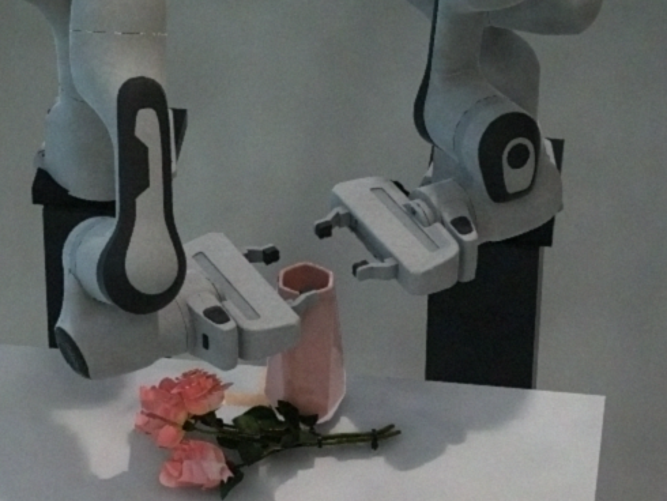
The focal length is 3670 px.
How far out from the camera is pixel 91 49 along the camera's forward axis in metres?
4.107

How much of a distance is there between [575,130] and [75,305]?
2.190 m

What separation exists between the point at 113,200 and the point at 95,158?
67 millimetres

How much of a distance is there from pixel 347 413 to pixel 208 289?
1.018 ft

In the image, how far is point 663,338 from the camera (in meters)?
5.751

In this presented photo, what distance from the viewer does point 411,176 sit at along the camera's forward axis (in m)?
6.092

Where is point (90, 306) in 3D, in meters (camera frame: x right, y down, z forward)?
(-0.275, 0.064, 4.152)

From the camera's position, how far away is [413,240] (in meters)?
4.289

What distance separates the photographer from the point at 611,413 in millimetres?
5601

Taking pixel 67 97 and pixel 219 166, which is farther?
pixel 219 166

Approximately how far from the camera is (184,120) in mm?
4834

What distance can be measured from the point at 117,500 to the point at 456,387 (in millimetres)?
455

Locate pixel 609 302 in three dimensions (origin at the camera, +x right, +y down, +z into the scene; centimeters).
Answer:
(43.7, 8.3, 582.2)

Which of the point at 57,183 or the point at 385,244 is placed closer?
the point at 385,244

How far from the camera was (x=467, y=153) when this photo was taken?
431.0 cm

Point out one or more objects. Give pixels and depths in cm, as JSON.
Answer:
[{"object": "rose", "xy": [187, 406], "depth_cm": 430.2}]

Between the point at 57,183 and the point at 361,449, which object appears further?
the point at 57,183

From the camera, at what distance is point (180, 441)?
4365 mm
